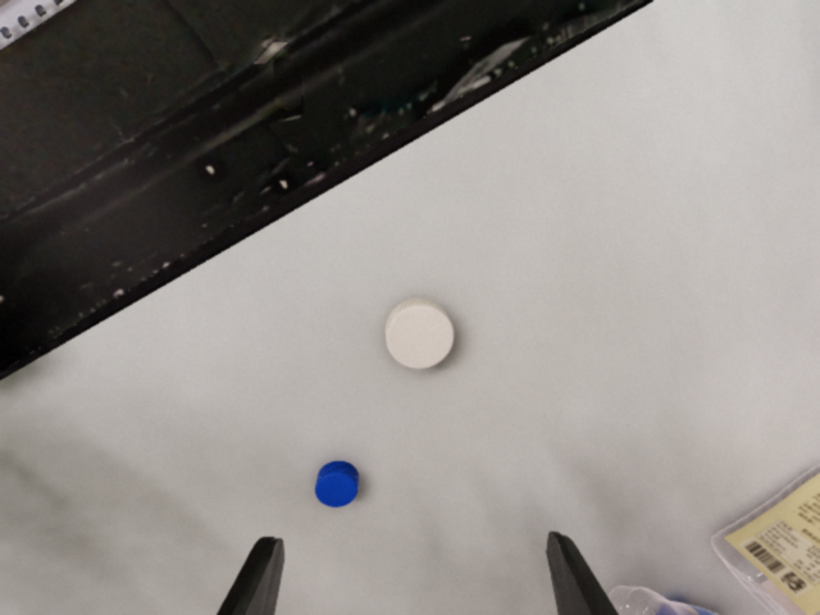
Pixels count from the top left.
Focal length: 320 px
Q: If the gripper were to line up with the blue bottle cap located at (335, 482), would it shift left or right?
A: Left
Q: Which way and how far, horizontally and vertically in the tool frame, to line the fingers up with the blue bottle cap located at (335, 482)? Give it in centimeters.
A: Left by 5.4 centimeters, down by 7.8 centimeters
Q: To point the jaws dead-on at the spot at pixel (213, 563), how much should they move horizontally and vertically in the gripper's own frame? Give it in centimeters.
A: Left by 15.4 centimeters, down by 15.8 centimeters
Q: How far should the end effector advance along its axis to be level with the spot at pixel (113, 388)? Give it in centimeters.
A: 11.5 centimeters
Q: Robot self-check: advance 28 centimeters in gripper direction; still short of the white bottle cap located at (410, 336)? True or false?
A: False
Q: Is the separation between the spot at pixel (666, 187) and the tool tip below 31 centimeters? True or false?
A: True
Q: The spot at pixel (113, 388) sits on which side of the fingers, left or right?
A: Left
